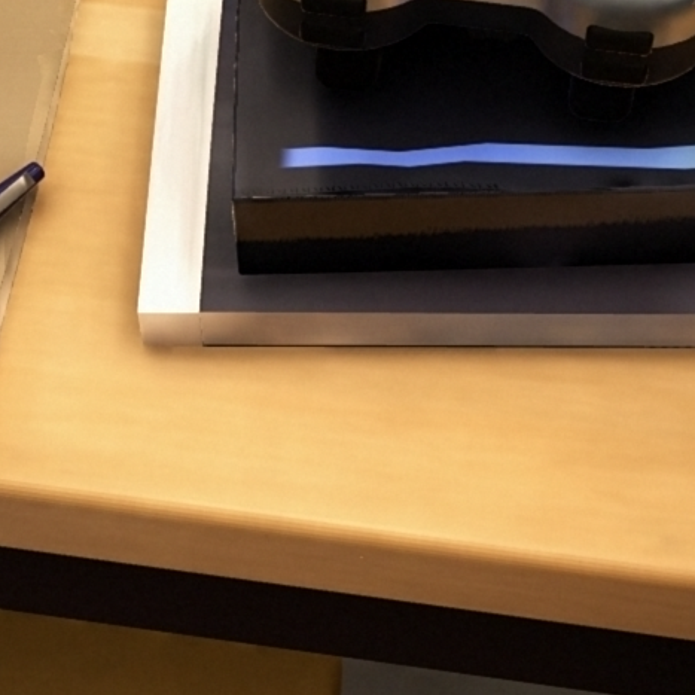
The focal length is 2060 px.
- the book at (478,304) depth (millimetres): 639
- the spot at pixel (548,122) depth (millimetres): 631
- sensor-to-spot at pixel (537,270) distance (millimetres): 647
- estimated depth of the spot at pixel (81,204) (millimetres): 688
